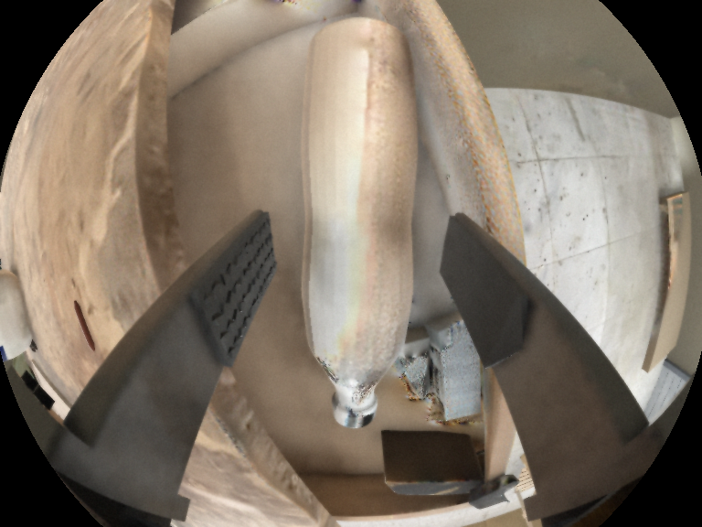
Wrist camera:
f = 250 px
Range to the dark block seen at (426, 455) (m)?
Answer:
That's 0.151 metres.
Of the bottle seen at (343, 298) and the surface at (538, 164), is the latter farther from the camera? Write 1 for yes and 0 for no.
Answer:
1
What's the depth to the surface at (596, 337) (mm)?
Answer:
Depth: 896 millimetres.
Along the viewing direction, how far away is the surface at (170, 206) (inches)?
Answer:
3.3 inches.
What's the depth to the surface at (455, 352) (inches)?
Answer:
The surface at (455, 352) sits about 5.6 inches away.
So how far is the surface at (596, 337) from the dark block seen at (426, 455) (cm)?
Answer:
I get 157.8 centimetres.
